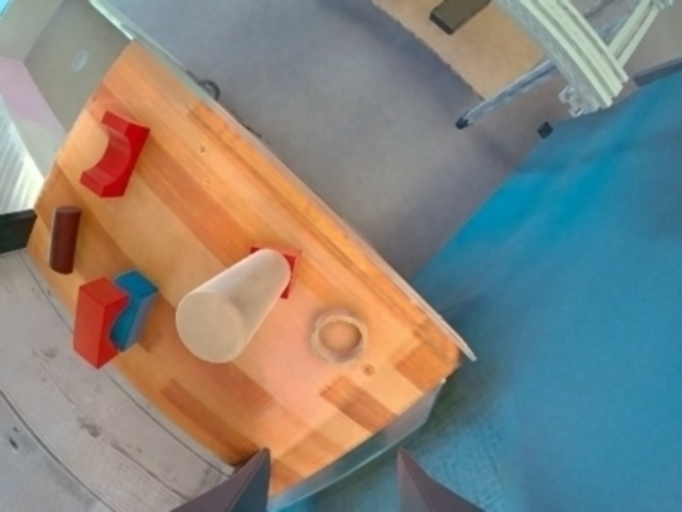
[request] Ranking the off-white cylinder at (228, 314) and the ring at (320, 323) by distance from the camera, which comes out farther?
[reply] ring
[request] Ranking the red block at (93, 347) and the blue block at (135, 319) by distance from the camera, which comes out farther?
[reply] blue block
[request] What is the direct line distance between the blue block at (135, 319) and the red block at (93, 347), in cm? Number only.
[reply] 4.1
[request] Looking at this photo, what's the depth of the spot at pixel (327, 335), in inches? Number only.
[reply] 9.2
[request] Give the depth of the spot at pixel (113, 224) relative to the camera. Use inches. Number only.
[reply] 8.8
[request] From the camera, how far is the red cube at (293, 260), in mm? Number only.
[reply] 192
